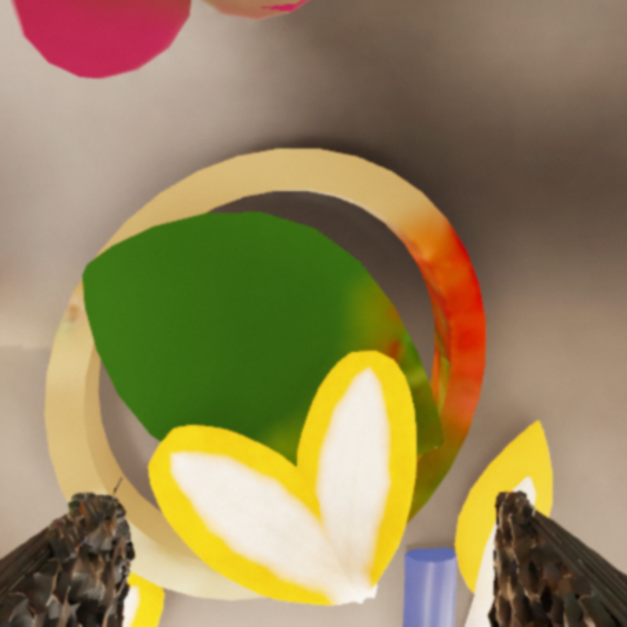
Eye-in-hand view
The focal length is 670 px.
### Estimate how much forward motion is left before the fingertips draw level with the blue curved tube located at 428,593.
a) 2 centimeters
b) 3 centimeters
b

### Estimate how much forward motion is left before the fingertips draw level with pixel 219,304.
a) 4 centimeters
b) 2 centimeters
a

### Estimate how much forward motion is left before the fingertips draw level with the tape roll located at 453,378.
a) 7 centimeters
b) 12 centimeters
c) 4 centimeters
c

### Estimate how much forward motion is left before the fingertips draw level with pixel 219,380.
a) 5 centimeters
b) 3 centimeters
b

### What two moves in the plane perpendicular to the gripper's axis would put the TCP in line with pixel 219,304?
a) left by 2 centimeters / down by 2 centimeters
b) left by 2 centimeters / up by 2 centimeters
b

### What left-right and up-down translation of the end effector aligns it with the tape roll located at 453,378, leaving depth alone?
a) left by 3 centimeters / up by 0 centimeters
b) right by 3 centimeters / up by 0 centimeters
b

